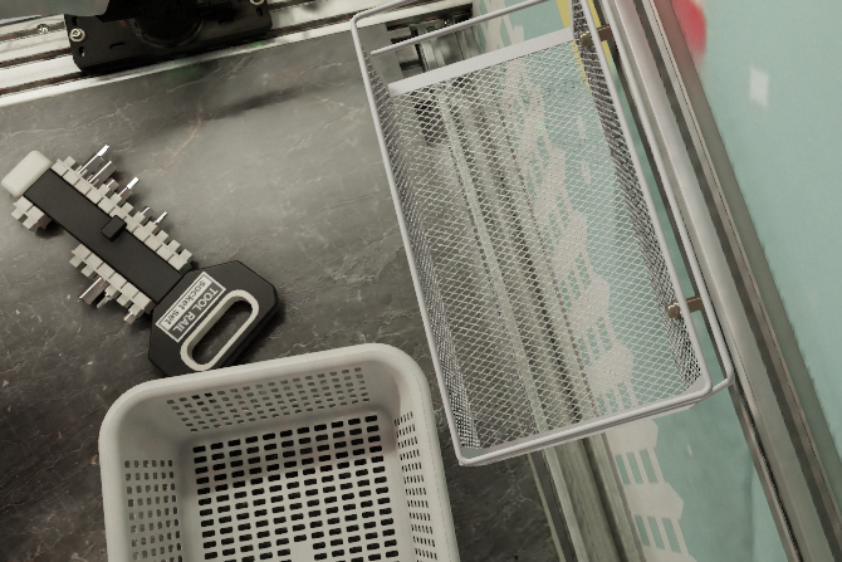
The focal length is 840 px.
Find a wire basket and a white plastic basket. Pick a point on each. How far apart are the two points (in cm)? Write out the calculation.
Wire basket: at (405, 199), depth: about 46.7 cm
White plastic basket: at (385, 380), depth: about 74.2 cm
Offset across the image: about 13.3 cm
Depth offset = 74.2 - 46.7 = 27.5 cm
Total distance = sqrt(offset across the image^2 + depth offset^2) = sqrt(13.3^2 + 27.5^2) = 30.5 cm
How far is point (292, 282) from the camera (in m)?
0.83
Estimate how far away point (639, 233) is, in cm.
48.3
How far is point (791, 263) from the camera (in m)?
0.40
